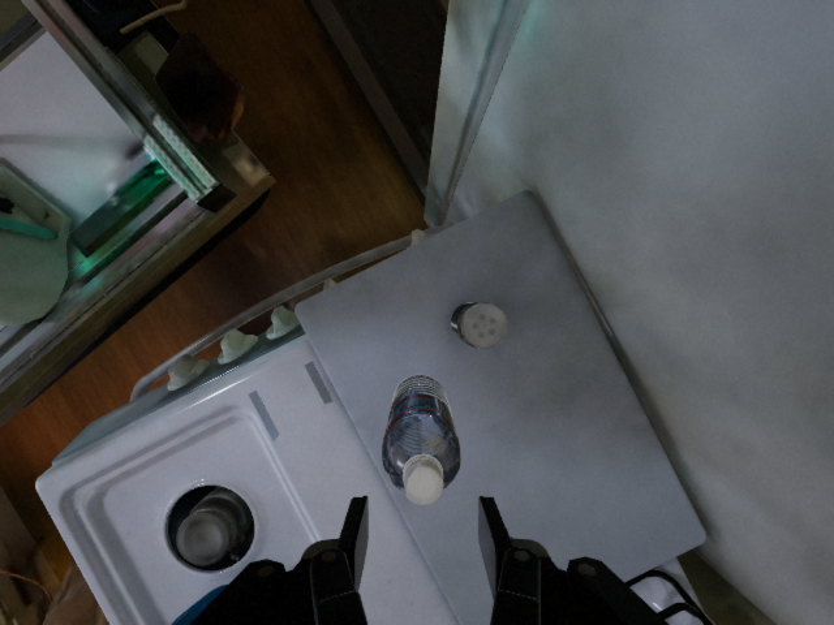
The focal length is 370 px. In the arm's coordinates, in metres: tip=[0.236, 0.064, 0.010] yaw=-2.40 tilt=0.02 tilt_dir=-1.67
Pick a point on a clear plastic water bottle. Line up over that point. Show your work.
Clear plastic water bottle: at (411, 436)
Where the gripper would land: (421, 473)
Gap right in the picture: about -0.006 m
Gap up in the picture: about 0.011 m
Picture right, in the arm's axes = (cos(yaw), sin(yaw)) = (cos(-2.40), sin(-2.40)) = (-0.737, -0.675)
Picture up, in the arm's axes = (-sin(yaw), cos(yaw)) = (0.675, -0.737)
Move = gap right * picture right + gap up * picture up = -0.006 * (-0.737, -0.675) + 0.011 * (0.675, -0.737) = (0.012, -0.004) m
Target = tip + move = (0.236, 0.064) + (0.012, -0.004) = (0.248, 0.060) m
Length of the move = sqrt(0.012^2 + (-0.004)^2) = 0.013 m
Lined up already (within 0.02 m)? 0.013 < 0.02, so yes
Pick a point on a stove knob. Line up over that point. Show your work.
Stove knob: at (237, 343)
Where the gripper would land: (421, 473)
Gap right in the picture: about -0.222 m
Gap up in the picture: about 0.048 m
Picture right, in the arm's axes = (cos(yaw), sin(yaw)) = (cos(-2.40), sin(-2.40)) = (-0.737, -0.675)
Picture up, in the arm's axes = (-sin(yaw), cos(yaw)) = (0.675, -0.737)
Move = gap right * picture right + gap up * picture up = -0.222 * (-0.737, -0.675) + 0.048 * (0.675, -0.737) = (0.196, 0.114) m
Target = tip + move = (0.236, 0.064) + (0.196, 0.114) = (0.432, 0.178) m
Length of the move = sqrt(0.196^2 + 0.114^2) = 0.227 m
Lined up already (within 0.02 m)? 0.227 >= 0.02, so no
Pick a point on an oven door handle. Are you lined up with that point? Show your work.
Oven door handle: at (330, 272)
Where the gripper would land: (421, 473)
Gap right in the picture: about -0.127 m
Gap up in the picture: about 0.144 m
Picture right, in the arm's axes = (cos(yaw), sin(yaw)) = (cos(-2.40), sin(-2.40)) = (-0.737, -0.675)
Picture up, in the arm's axes = (-sin(yaw), cos(yaw)) = (0.675, -0.737)
Move = gap right * picture right + gap up * picture up = -0.127 * (-0.737, -0.675) + 0.144 * (0.675, -0.737) = (0.191, -0.020) m
Target = tip + move = (0.236, 0.064) + (0.191, -0.020) = (0.427, 0.044) m
Length of the move = sqrt(0.191^2 + (-0.020)^2) = 0.192 m
Lined up (within 0.02 m)? 0.192 >= 0.02, so no
